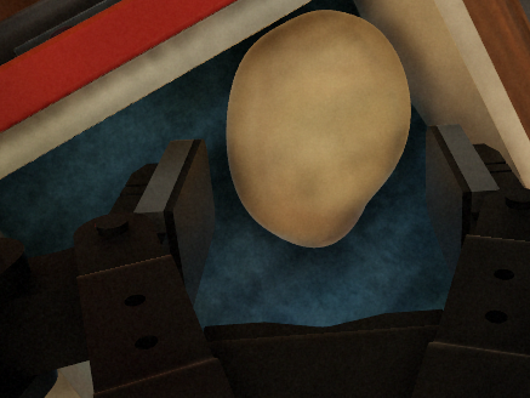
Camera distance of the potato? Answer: Roughly 150 mm.
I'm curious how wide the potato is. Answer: Roughly 41 mm.
